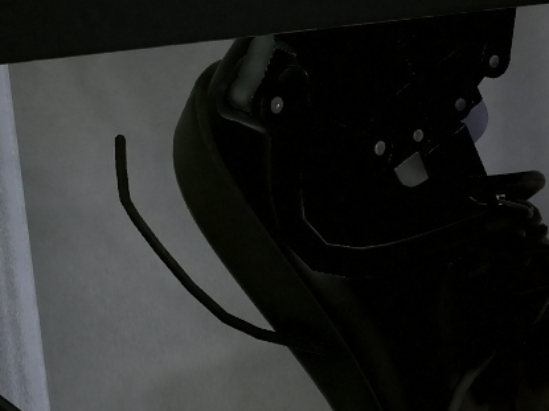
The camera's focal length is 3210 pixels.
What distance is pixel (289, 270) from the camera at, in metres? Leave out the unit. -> 1.12
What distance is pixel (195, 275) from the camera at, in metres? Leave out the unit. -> 2.09
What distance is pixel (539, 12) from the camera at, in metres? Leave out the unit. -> 2.05
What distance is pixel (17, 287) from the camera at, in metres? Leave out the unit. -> 2.08
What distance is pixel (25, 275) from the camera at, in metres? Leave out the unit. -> 2.08
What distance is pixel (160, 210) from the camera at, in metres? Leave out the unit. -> 2.08
